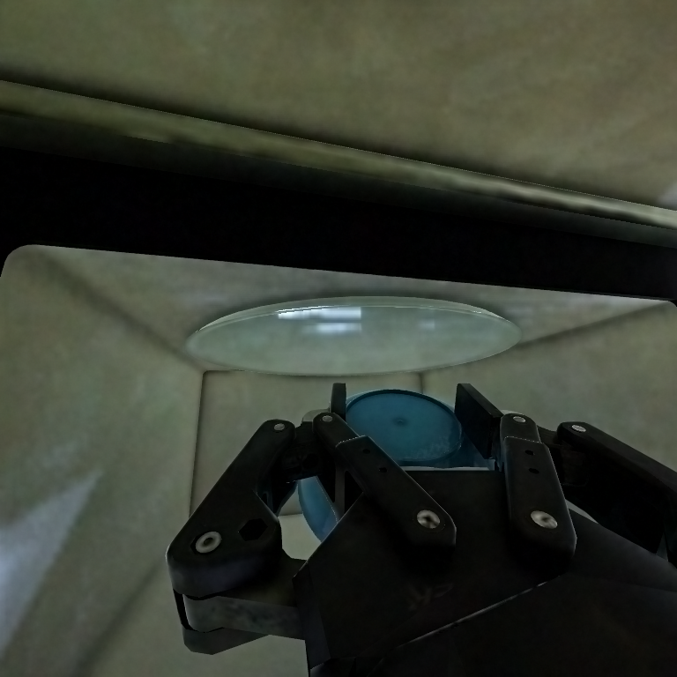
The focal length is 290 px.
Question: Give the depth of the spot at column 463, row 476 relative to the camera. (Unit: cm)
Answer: Roughly 8.7 cm.

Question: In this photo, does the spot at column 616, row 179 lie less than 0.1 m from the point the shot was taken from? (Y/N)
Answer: N.

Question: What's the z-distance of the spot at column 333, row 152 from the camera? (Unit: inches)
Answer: Roughly 5.3 in.

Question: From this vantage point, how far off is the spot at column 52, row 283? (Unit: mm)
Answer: Roughly 132 mm.

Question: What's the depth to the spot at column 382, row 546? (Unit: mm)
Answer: Roughly 65 mm.

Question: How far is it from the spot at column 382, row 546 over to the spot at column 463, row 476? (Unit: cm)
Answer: Roughly 3.6 cm.

